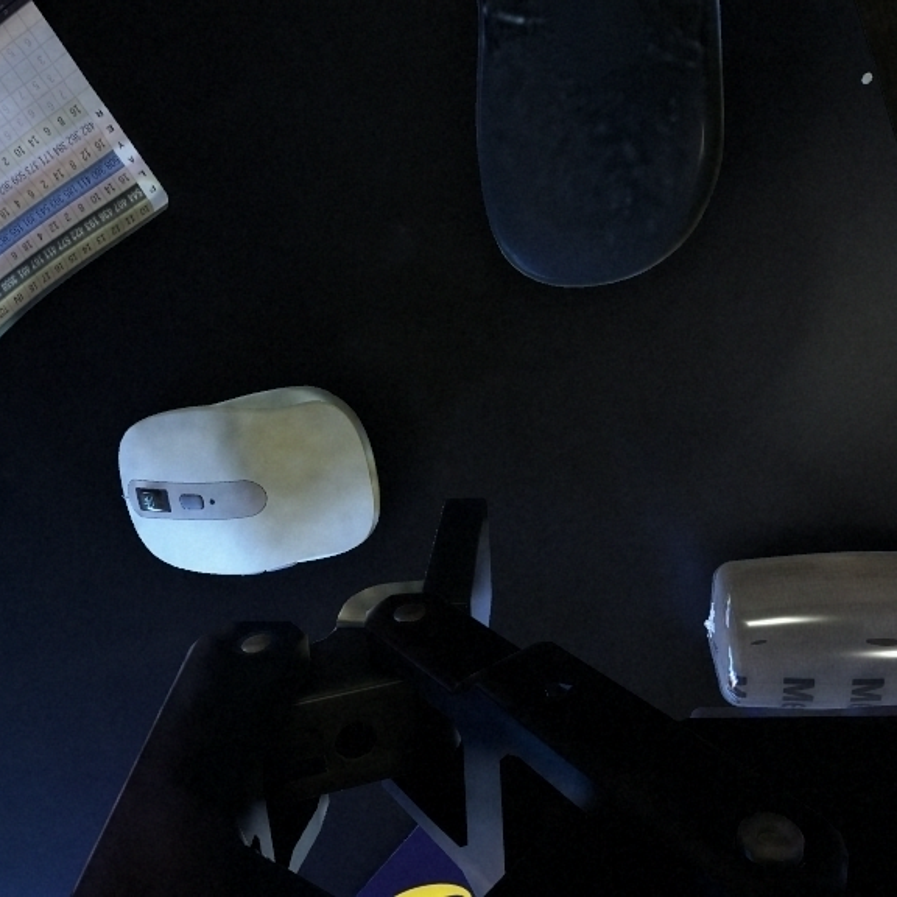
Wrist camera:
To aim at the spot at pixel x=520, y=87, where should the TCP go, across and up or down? left by 0.041 m; up by 0.079 m
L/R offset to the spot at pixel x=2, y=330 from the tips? left by 0.229 m
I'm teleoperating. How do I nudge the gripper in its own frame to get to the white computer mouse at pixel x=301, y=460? left by 0.116 m; down by 0.036 m; forward by 0.120 m
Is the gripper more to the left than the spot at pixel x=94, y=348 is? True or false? false
